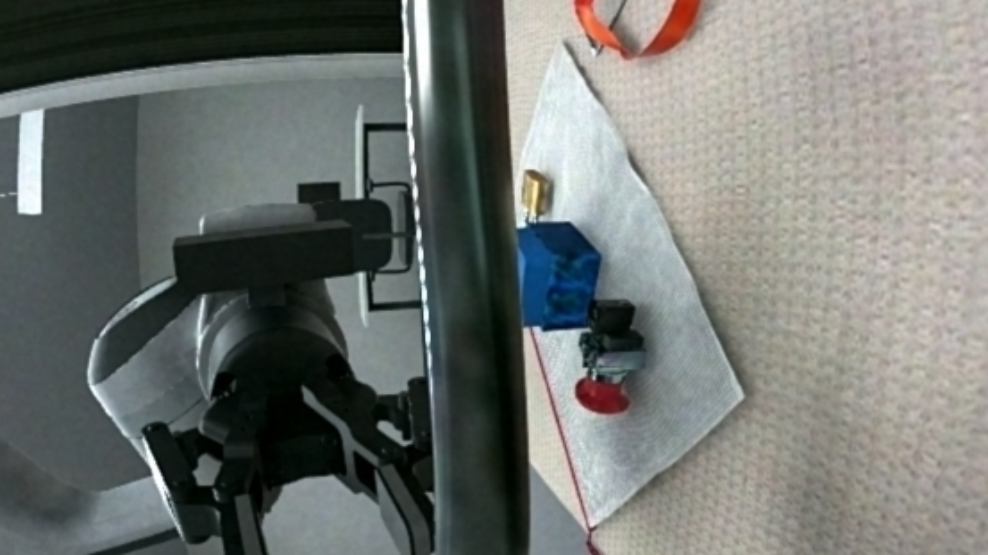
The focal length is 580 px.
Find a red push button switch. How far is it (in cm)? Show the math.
Location: (602, 345)
Endpoints: (607, 413), (616, 300)
Apparent size = √((616 − 607)² + (413 − 300)²) = 113 px
Physical size ≈ 7.3 cm
Distance from the camera = focal length × physical size / apparent size = 580 × 7.3 / 113 = 37.5 cm
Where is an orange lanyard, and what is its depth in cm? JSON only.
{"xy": [602, 0], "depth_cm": 37.8}
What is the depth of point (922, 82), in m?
0.163
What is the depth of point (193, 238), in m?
0.247
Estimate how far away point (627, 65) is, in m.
0.362
